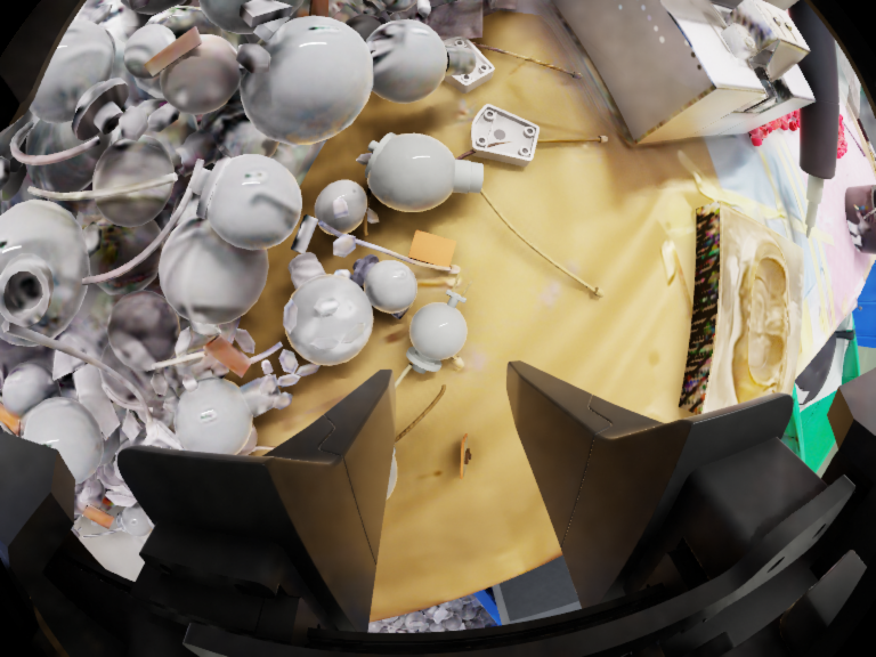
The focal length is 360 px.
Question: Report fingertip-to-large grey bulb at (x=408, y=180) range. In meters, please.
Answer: 0.076 meters

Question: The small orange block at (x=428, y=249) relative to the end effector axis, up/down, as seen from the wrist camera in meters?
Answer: 0.032 meters up

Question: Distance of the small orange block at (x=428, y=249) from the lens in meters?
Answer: 0.156 meters

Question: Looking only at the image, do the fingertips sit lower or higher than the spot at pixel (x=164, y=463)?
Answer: higher

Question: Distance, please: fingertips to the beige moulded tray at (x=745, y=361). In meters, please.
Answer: 0.168 meters

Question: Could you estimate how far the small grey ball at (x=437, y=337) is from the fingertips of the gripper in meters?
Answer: 0.031 meters

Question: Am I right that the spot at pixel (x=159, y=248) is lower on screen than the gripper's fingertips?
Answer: no

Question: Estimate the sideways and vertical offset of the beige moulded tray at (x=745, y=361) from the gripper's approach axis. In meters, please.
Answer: 0.166 meters right; 0.013 meters down

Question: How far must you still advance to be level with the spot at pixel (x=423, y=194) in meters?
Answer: 0.045 meters

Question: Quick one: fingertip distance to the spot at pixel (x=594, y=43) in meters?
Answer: 0.201 meters

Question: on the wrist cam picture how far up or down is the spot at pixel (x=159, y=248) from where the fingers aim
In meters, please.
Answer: 0.046 meters up

